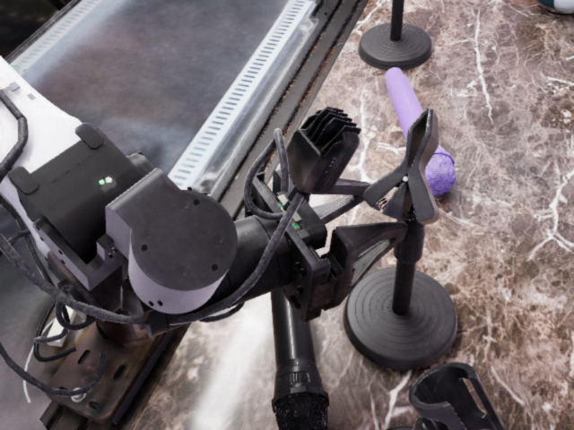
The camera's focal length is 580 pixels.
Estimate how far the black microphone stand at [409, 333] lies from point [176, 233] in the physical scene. 31.6 centimeters.
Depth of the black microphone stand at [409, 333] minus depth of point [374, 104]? -25.5 centimeters.
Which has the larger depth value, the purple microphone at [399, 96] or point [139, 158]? The purple microphone at [399, 96].
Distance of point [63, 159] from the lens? 37.8 centimeters.
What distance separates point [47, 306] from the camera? 62.0 centimeters.
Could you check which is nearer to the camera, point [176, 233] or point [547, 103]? Point [176, 233].
